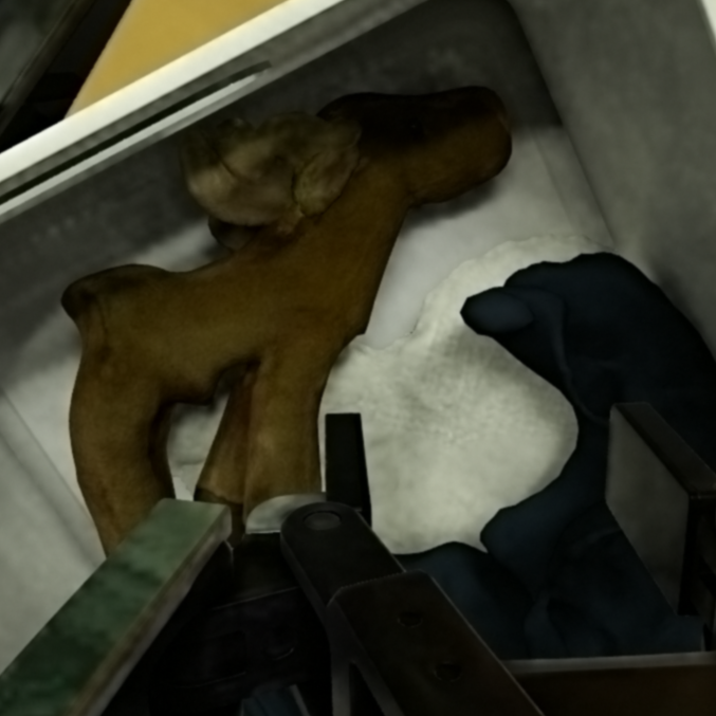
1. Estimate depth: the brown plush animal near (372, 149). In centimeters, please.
28.2 centimeters.
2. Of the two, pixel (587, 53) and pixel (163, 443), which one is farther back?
Pixel (163, 443).
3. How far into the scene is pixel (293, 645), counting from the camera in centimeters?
11.9 centimeters.
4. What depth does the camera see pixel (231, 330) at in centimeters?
29.6 centimeters.
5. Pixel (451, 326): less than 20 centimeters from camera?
No.
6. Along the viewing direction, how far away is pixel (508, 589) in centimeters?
34.7 centimeters.
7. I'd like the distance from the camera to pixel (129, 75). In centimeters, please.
32.9 centimeters.
